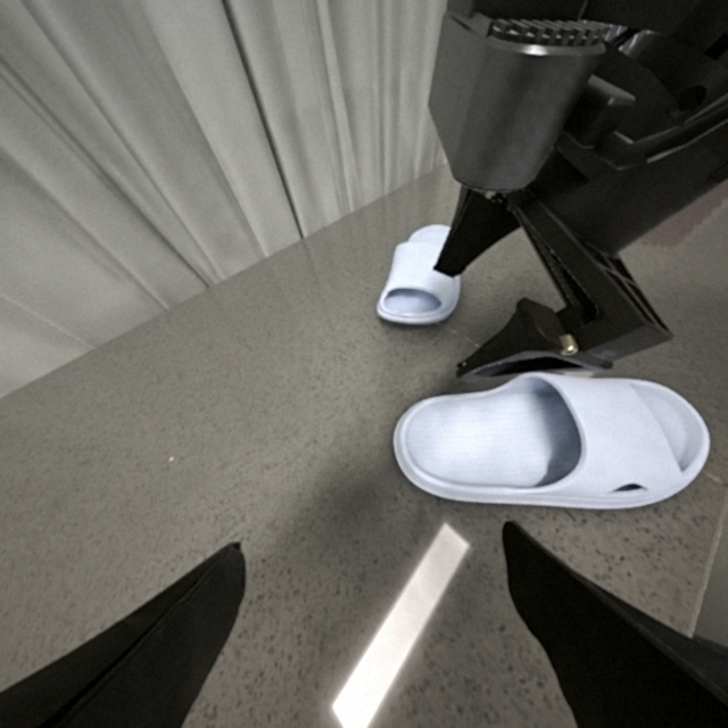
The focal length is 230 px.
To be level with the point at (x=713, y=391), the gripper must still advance 128 mm.
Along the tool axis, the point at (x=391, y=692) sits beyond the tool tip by 56 mm.
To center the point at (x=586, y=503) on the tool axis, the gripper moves 157 mm to the right and 30 mm down.
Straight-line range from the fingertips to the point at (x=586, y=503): 181 mm.
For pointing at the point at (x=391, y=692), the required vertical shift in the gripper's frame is down.
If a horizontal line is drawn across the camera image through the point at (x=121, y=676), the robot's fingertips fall above it.
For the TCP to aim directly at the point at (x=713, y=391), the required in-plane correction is 321 mm to the right and 46 mm up.
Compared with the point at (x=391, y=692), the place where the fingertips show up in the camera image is higher.
